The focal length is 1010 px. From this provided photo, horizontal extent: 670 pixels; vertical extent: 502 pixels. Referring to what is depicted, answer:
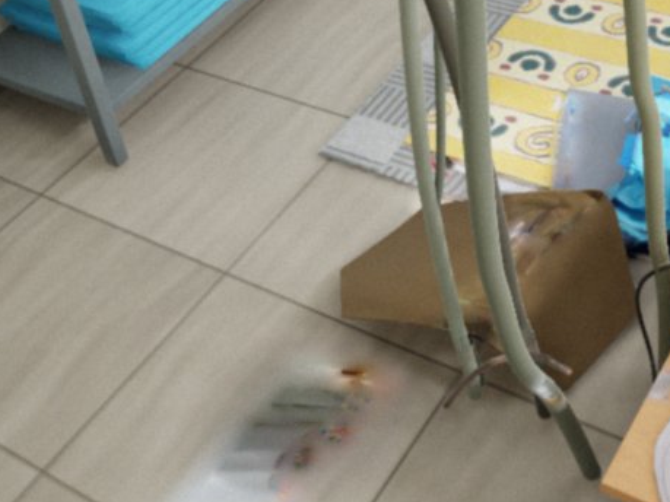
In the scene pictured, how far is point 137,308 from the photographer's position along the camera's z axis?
5.596 feet

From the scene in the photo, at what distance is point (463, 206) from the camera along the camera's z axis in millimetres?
1724

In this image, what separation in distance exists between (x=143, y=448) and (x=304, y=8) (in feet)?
3.900

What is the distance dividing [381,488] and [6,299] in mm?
765

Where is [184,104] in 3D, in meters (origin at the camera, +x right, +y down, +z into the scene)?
(-0.313, -0.305, 2.100)

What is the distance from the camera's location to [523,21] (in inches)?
84.24

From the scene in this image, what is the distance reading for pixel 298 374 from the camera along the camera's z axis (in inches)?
61.81

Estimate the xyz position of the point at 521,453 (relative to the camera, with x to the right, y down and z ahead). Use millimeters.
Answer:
(263, 285, 1427)

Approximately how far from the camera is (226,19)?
2.308 m

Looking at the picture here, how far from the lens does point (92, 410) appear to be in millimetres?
1563

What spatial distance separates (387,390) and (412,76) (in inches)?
22.58

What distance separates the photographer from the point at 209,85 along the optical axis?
2137 millimetres

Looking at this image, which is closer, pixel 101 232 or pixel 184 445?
pixel 184 445

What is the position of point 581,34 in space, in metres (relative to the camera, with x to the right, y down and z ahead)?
(0.505, -0.444, 2.082)

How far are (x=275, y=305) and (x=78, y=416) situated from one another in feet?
1.187

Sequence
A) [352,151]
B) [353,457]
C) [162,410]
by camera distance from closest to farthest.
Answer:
[353,457] < [162,410] < [352,151]

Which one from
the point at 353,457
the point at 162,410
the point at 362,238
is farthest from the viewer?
the point at 362,238

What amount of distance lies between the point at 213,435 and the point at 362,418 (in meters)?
0.224

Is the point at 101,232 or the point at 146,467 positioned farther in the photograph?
the point at 101,232

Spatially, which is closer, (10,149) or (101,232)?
(101,232)

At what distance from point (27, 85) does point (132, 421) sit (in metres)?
0.792

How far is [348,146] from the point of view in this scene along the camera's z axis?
6.333ft

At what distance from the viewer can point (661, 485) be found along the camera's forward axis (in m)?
1.037
